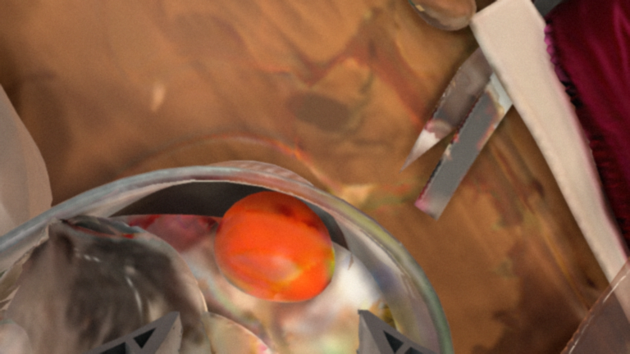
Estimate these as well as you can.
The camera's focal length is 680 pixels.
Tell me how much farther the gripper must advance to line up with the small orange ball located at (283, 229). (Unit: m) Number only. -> 0.046
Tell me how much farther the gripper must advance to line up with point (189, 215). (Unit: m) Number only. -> 0.062
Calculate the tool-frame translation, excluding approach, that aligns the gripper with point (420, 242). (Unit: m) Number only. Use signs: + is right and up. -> 0.051, -0.026
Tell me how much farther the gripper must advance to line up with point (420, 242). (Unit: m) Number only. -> 0.118
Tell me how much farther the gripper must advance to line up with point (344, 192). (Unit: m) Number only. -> 0.118
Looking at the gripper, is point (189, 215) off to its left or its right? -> left
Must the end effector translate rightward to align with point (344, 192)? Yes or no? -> Yes
